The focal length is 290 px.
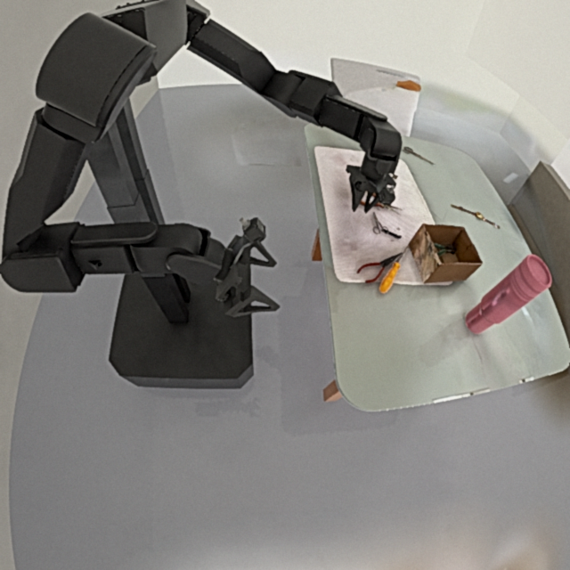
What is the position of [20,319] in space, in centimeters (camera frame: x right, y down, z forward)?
(-148.5, 19.3, 117.4)

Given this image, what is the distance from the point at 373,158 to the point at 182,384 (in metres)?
1.075

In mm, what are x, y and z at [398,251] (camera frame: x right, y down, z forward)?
(314, -92, 768)

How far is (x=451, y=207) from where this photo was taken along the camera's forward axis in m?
0.906

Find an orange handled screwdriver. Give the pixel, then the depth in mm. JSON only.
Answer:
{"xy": [383, 289], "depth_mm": 675}

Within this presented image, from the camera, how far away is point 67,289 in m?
0.396

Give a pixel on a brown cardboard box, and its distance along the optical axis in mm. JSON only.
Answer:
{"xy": [462, 260], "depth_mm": 746}

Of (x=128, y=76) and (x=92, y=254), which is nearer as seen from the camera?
(x=128, y=76)

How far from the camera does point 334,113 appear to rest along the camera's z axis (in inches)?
22.56

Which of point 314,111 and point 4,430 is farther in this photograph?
point 4,430

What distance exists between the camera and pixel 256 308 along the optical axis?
1.590 feet

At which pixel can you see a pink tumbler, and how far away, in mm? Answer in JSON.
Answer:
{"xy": [490, 307], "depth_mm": 567}

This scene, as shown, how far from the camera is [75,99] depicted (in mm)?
210

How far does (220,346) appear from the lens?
1111 mm

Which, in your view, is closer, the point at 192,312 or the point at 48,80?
the point at 48,80

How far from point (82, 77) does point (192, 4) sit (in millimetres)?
438

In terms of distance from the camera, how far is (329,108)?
1.882 feet

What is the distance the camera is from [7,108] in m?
0.825

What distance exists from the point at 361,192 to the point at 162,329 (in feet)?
3.058

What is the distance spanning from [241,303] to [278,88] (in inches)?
21.34
